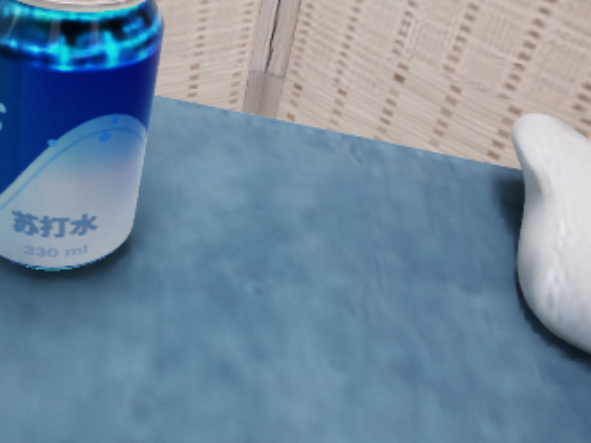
(1) I'd like to know how much farther pixel [481, 282] is than pixel [45, 100] from where the camera is. I need it in inches. Number only.
Solution: 4.3
(2) Can you tell how far pixel [325, 178] is from the camera? I need it in inches. Number only.
Solution: 14.2
(3) Report the point-to-point distance between pixel [325, 178] and pixel [542, 36]. I need it in inches. Number only.
Solution: 15.8
(4) For this image, determine the depth of pixel [181, 410]. I need it in inches. Number only.
Solution: 9.0
(5) How far off is pixel [247, 261] from pixel [181, 410]? I need it in inches. Number only.
Solution: 3.3
(6) Would pixel [247, 261] be more than 19 in from the camera in this shot? (Y/N)
Solution: N
(7) Does the camera see pixel [542, 36] from a shorter distance than pixel [219, 403]? (Y/N)
Solution: N
